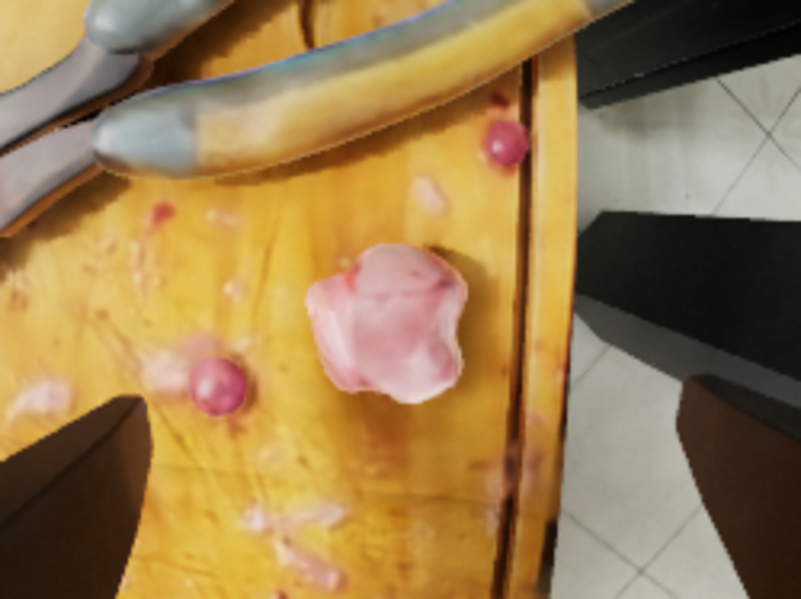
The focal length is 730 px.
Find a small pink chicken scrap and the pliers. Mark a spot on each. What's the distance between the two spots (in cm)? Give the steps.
Small pink chicken scrap: at (405, 299), depth ~ 13.0 cm
Pliers: at (24, 142), depth ~ 13.4 cm
Offset across the image ~ 8.0 cm
Depth offset = 13.4 - 13.0 = 0.4 cm
Distance = sqrt(offset across the image**2 + depth offset**2) = sqrt(8.0**2 + 0.4**2) = 8.0 cm
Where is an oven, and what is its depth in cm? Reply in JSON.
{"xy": [789, 43], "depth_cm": 45.3}
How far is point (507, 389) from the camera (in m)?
0.148
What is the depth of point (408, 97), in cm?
13.0
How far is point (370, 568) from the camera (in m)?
0.147
